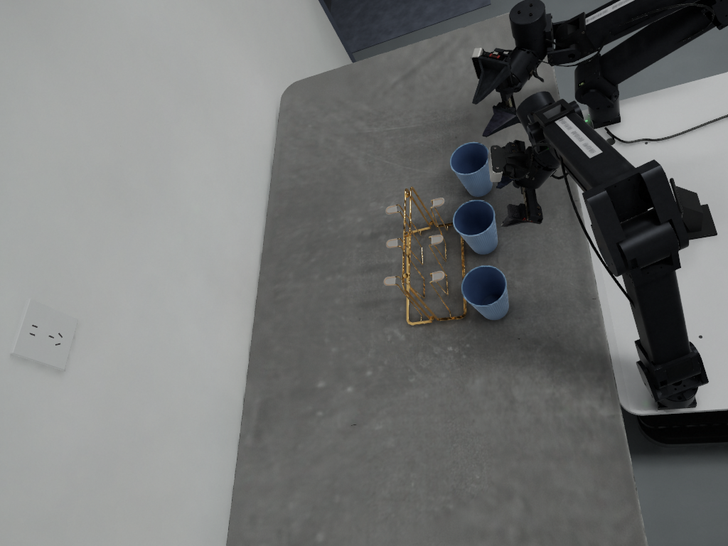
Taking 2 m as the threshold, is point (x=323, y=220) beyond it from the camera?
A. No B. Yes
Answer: A
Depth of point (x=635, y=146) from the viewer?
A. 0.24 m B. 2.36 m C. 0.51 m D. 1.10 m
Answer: D
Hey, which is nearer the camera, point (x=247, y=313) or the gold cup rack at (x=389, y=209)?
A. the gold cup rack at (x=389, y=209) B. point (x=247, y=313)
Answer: A
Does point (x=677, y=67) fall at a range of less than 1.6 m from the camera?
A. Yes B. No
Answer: B
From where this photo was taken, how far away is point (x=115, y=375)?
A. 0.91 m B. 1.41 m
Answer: A
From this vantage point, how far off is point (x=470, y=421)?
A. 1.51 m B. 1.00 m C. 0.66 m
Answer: B
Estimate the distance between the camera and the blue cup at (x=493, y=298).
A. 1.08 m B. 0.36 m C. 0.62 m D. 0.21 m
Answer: A
